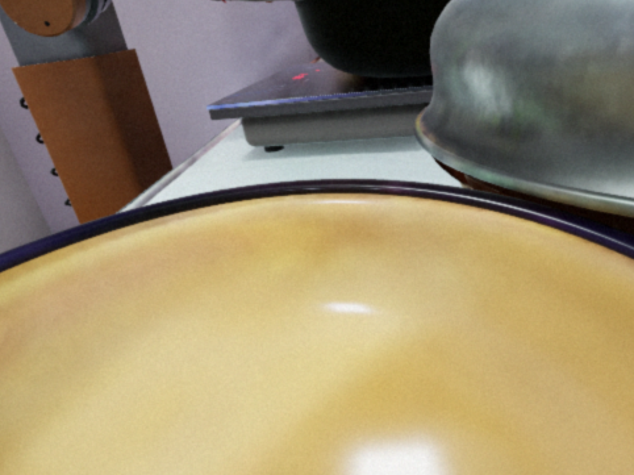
### Tell which is farther away: pixel [318, 248] or pixel [536, 411].
1) pixel [536, 411]
2) pixel [318, 248]
2

### Estimate the camera's range to pixel [107, 388].
1) 33 mm
2) 85 mm
3) 53 mm
4) 135 mm
4

### What is the direct line distance between pixel [333, 465] and pixel [203, 209]?
1) 128 mm
2) 39 mm
3) 58 mm
4) 86 mm
4

### Tell me the distance from the viewpoint to pixel [203, 209].
1) 142 mm
2) 261 mm
3) 478 mm
1

### how far is it pixel [107, 388] to pixel [40, 359]
1) 20 mm
2) 9 mm
3) 5 mm
4) 41 mm
1

### Depth of pixel [333, 465] from the viewer?
1) 128 mm
2) 35 mm
3) 67 mm
1

